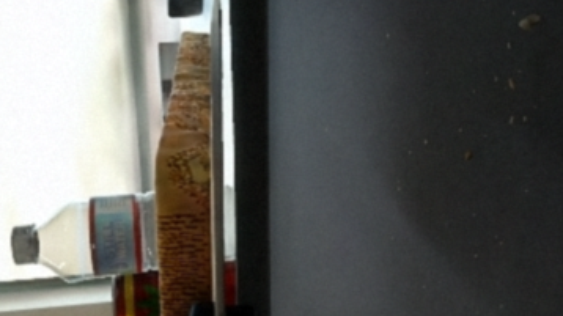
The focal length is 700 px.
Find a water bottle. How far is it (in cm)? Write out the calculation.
Pixel: (129, 249)
Edge pixels: (80, 201), (91, 278)
Span in the image = √((91 - 80)² + (278 - 201)²) = 78 px
Real span ≈ 6.0 cm
Distance from the camera = focal length · real span / span in the image = 700 · 6.0 / 78 = 53.8 cm
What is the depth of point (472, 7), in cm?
17.4
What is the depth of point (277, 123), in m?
0.453
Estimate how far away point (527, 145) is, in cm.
15.3
